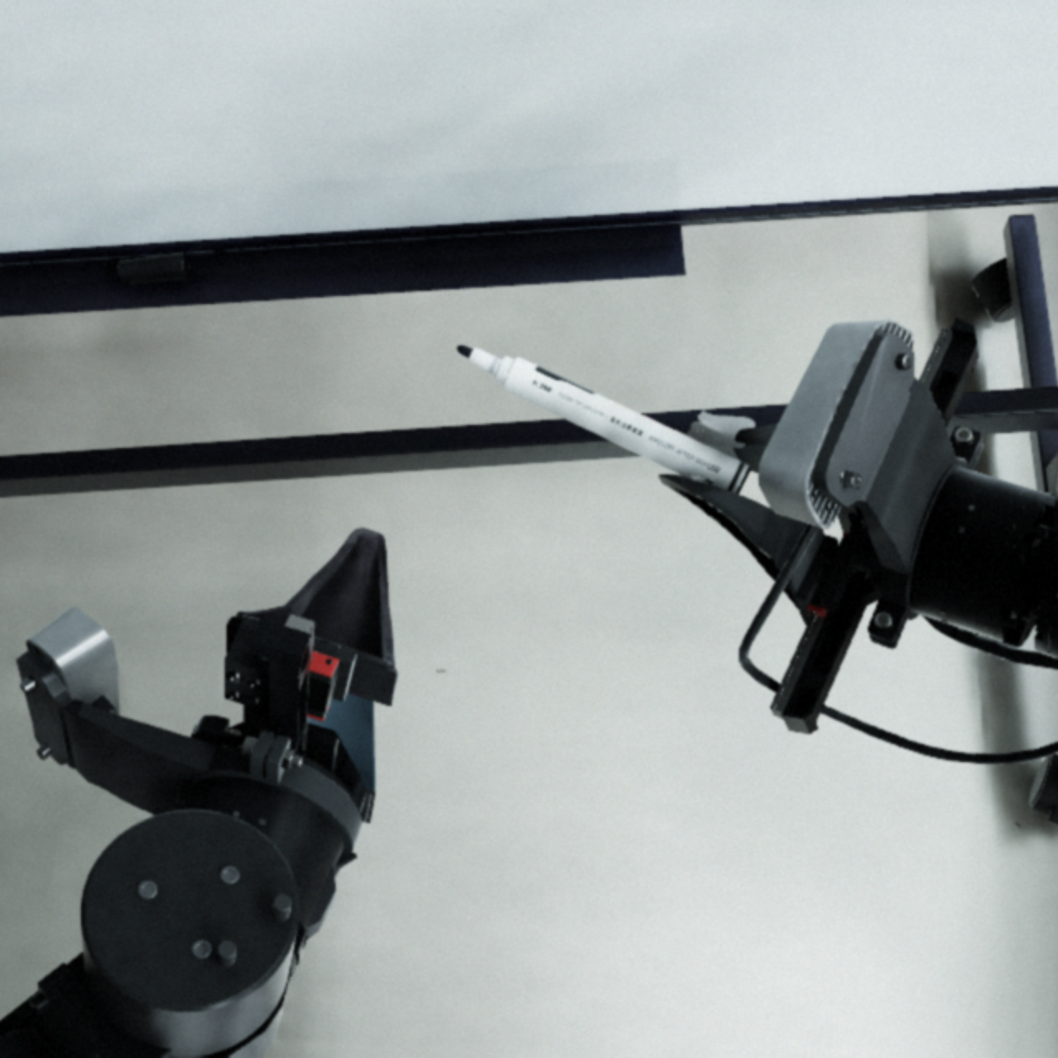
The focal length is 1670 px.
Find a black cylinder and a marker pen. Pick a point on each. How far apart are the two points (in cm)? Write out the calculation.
Black cylinder: pixel (133, 276), depth: about 91.8 cm
Marker pen: pixel (551, 399), depth: about 67.8 cm
Offset across the image: about 23.8 cm
Depth offset = 91.8 - 67.8 = 24.0 cm
Total distance = sqrt(offset across the image^2 + depth offset^2) = sqrt(23.8^2 + 24.0^2) = 33.8 cm
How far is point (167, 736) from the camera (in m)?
0.576
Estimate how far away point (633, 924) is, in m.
1.436
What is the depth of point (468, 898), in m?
1.454
